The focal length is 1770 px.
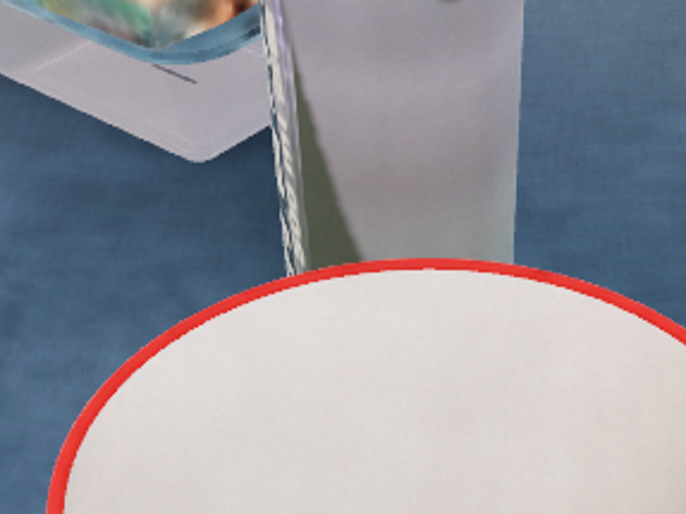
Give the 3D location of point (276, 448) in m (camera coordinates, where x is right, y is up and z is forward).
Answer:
(-0.012, -0.034, 0.314)

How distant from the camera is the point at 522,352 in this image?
1.009ft

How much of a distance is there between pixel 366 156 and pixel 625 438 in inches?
3.58

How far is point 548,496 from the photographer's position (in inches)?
12.53

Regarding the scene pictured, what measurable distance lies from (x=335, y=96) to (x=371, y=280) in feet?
0.21

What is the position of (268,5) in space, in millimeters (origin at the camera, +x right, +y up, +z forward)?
(-15, 51, 359)

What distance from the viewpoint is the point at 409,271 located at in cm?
30.5

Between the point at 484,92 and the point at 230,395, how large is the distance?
9.4 cm

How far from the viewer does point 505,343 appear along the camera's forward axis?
1.011 feet

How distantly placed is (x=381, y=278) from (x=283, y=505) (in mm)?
47

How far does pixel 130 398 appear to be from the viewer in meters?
0.28

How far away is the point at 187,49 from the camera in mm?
499

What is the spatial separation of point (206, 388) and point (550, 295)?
60mm

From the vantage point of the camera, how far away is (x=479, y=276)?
0.996 feet

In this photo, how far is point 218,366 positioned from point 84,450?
0.04m

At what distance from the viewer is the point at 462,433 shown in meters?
0.32

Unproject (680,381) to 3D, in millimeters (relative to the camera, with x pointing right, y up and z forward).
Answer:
(55, -20, 287)

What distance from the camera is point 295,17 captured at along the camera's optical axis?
1.156 ft
